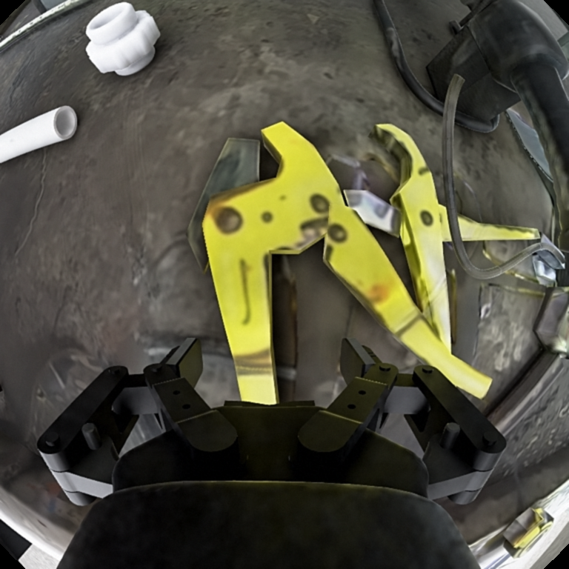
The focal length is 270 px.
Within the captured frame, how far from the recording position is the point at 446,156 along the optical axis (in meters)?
0.103

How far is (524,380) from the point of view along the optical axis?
0.550 ft

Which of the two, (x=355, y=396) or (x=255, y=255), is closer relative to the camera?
(x=355, y=396)

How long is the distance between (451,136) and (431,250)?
0.244 feet

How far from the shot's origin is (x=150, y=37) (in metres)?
0.131

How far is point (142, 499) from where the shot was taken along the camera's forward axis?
2.1 centimetres

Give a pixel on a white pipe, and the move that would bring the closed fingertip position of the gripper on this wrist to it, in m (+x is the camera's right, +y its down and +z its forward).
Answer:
[43, 135], offset (-0.202, -0.169, -0.016)

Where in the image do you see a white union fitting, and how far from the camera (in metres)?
(123, 32), 0.111 metres

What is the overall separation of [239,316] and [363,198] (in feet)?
0.341

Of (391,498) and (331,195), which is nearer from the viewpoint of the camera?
(391,498)

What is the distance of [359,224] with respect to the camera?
0.140m

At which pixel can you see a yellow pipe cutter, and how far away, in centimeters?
(298,214), 14.1 centimeters

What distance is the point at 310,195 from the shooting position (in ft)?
0.461

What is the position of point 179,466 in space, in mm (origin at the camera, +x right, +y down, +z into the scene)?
(-26, 45, 51)

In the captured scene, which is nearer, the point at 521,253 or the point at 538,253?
the point at 521,253

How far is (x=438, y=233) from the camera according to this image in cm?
15.1

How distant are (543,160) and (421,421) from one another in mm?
286

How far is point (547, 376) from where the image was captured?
152 millimetres

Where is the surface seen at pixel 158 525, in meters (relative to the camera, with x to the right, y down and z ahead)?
(-0.013, 0.025, 0.017)

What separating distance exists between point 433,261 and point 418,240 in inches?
0.70

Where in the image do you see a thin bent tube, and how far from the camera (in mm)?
(455, 231), 116 mm
